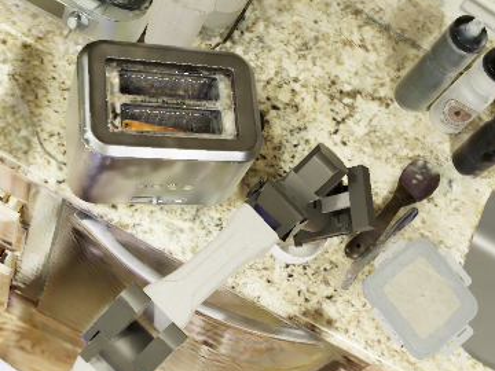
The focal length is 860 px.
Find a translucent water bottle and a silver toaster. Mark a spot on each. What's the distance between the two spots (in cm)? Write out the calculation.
Translucent water bottle: at (459, 110), depth ≈ 157.4 cm
Silver toaster: at (145, 169), depth ≈ 122.9 cm
Gap across the image ≈ 51.0 cm
Depth gap = 157.4 - 122.9 = 34.5 cm
Total distance = sqrt(gap across the image^2 + depth gap^2) = sqrt(51.0^2 + 34.5^2) = 61.6 cm
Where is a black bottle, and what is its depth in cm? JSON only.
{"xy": [479, 149], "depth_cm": 155.5}
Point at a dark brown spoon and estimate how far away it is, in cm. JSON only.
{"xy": [409, 184], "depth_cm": 158.1}
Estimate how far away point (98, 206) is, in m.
1.345
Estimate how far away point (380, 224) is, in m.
1.503
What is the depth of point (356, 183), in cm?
121.3
